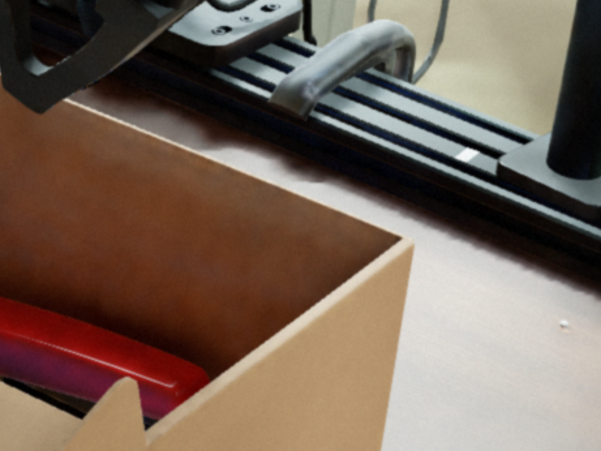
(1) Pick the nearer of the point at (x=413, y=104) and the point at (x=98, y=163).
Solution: point at (x=98, y=163)
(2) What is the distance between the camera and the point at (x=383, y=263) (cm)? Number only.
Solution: 62
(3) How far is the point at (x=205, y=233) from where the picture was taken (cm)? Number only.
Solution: 68
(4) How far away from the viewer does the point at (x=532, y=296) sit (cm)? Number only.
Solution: 82
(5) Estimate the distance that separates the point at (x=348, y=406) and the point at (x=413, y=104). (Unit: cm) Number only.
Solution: 30
